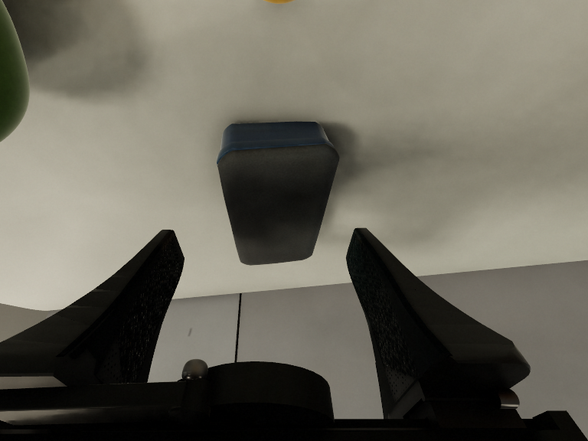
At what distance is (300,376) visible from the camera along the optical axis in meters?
0.07

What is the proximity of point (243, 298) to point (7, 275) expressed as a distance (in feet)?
0.94

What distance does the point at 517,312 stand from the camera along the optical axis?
0.28m

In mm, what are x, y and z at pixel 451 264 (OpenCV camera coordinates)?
(164, 47, 284)

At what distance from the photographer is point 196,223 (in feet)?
0.64

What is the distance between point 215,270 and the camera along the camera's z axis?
28.5cm

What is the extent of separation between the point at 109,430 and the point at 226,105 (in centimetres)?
11.9

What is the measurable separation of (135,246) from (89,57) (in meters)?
0.17

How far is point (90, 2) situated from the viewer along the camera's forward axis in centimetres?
7.8

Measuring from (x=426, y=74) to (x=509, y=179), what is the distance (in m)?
0.10

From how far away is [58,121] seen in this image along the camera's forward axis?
11.3cm

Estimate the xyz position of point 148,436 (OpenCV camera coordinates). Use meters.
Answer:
(-0.040, 0.058, 0.066)

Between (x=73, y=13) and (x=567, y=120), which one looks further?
(x=567, y=120)

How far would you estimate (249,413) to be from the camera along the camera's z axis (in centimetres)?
6.4

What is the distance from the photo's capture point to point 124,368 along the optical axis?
8.3 cm

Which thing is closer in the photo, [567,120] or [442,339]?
[442,339]

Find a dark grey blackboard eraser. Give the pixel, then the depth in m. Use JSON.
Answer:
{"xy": [269, 165], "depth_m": 0.110}

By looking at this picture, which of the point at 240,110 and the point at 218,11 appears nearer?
the point at 218,11
